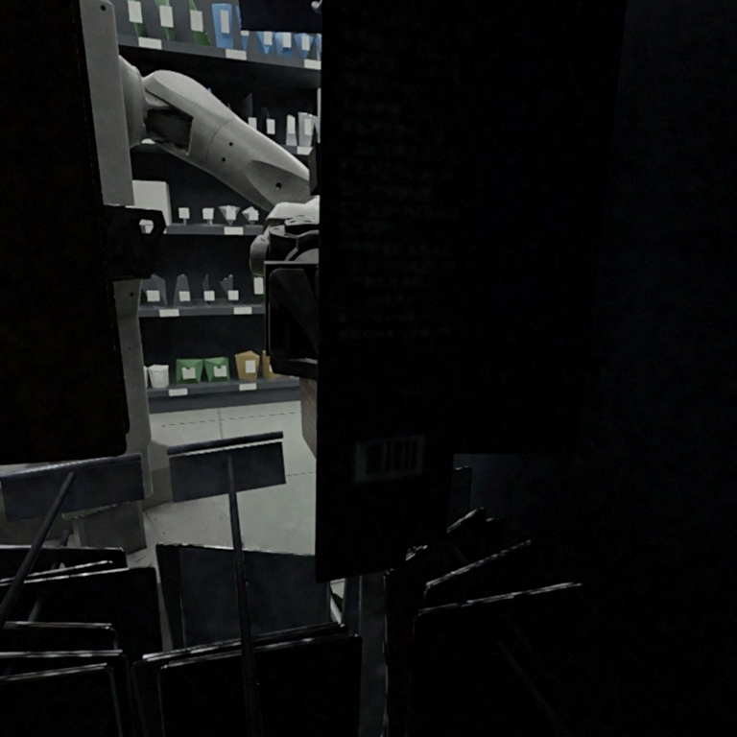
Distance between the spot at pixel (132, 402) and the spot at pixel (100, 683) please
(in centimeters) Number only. 78.9
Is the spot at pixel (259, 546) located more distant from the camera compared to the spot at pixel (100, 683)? yes
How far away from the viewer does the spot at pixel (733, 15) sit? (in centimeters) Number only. 23.0
